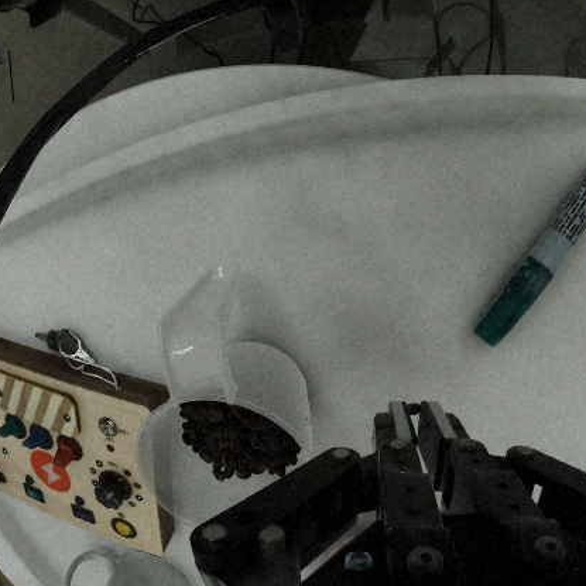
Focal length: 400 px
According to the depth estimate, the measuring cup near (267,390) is 174mm from the camera.
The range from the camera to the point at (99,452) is 240mm.
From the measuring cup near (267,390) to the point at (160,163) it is 130mm.
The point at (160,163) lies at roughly 199mm from the camera.
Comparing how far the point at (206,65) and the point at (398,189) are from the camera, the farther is the point at (206,65).
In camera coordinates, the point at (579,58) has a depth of 731mm.
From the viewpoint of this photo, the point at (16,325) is 261mm away.
